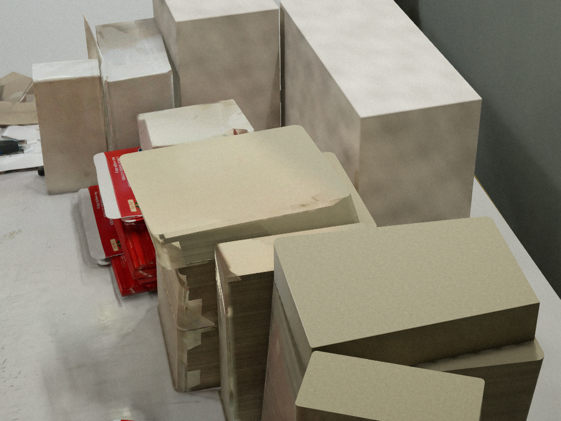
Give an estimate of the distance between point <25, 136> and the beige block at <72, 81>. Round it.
0.3 m
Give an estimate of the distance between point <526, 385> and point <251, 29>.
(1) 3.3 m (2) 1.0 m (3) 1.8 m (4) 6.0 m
(2) 1.0 m
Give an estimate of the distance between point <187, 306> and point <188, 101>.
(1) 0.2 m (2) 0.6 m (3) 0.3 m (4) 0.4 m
(2) 0.6 m
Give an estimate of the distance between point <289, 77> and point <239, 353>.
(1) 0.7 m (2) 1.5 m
(1) 0.7 m
